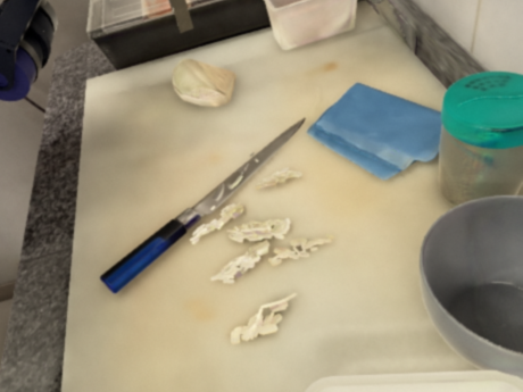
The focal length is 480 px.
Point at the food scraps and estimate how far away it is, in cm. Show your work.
Location: (262, 326)
Edge pixels: (260, 308), (269, 332)
Span in the image = sqrt((269 - 260)**2 + (332 - 308)**2) = 26 px
Actual span ~ 2.4 cm
Distance from the camera = focal length * actual span / span in the image = 480 * 2.4 / 26 = 44.3 cm
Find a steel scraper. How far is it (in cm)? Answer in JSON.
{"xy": [384, 6], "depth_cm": 69.9}
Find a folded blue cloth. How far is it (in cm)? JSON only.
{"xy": [388, 136], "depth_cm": 57.0}
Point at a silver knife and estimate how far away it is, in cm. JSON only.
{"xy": [190, 215], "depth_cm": 55.1}
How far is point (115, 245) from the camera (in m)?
0.561
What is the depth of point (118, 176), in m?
0.646
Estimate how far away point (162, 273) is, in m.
0.520
